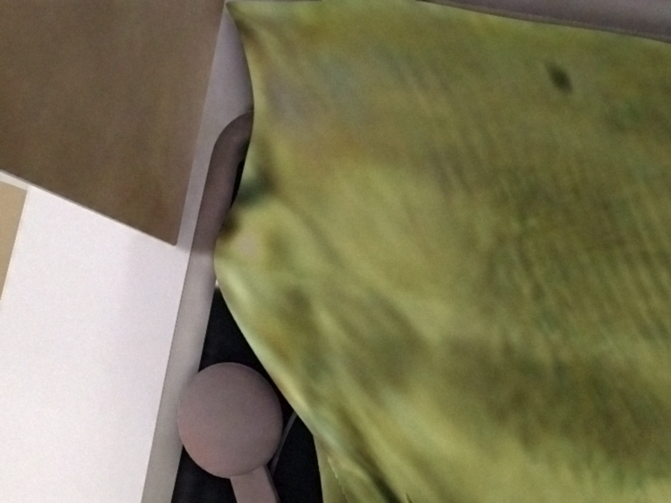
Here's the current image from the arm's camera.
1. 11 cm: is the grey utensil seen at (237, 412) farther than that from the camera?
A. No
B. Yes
B. Yes
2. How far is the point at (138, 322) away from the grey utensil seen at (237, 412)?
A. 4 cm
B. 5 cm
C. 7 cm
A. 4 cm
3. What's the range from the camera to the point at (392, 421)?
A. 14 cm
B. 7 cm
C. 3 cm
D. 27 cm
A. 14 cm
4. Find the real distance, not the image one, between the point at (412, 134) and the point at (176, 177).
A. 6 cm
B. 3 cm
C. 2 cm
A. 6 cm
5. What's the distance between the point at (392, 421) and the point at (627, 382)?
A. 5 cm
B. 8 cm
A. 5 cm
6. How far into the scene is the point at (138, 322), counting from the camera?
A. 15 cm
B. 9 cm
A. 15 cm
